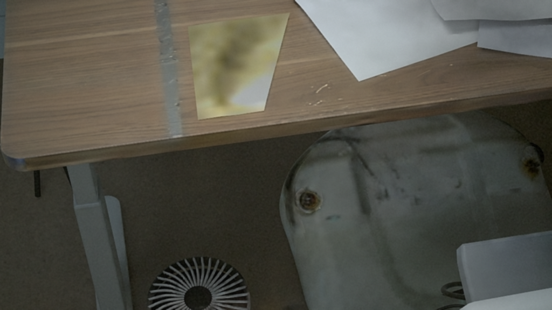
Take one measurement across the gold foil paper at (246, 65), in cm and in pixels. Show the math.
Actual size ≈ 11.1 cm
Endpoints: (193, 72), (276, 62)
Size in the image = √((276 − 193)² + (72 − 62)²) = 84 px
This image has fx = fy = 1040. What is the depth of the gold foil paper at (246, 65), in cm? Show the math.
Depth = focal length × actual size / size in the image = 1040 × 11.1 / 84 = 137.4 cm
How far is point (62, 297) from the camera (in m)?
2.198
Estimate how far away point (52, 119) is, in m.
1.317
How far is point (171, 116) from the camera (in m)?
1.314
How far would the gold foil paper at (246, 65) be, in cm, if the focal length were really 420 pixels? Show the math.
Depth = focal length × actual size / size in the image = 420 × 11.1 / 84 = 55.5 cm
